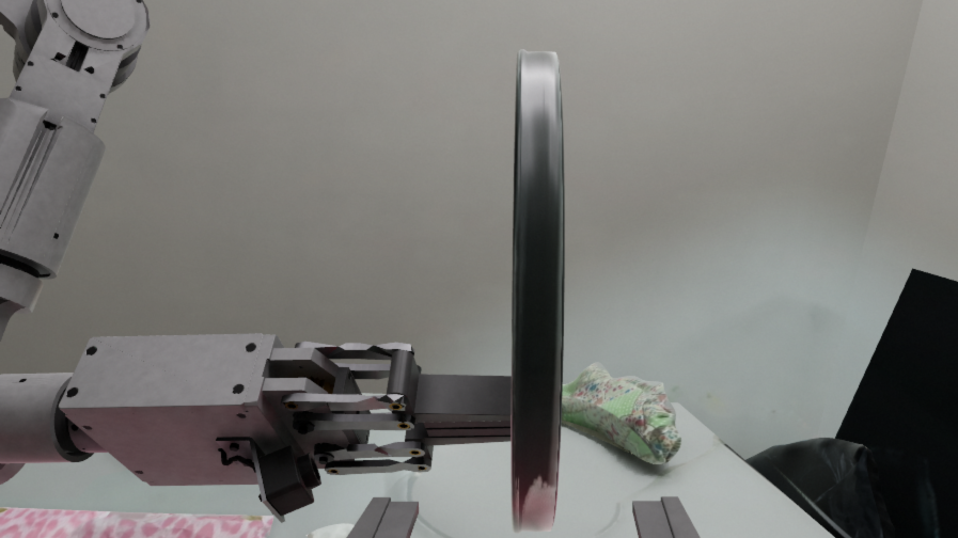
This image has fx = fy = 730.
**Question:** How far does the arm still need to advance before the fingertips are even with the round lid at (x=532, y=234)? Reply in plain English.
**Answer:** Approx. 0.028 metres.

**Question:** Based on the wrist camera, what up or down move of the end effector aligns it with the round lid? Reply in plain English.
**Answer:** Roughly 0.077 metres up.

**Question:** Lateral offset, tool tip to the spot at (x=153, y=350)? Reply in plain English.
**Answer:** 0.185 metres left, approximately.

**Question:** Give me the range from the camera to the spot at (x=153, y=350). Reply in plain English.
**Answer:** It's 0.352 metres away.

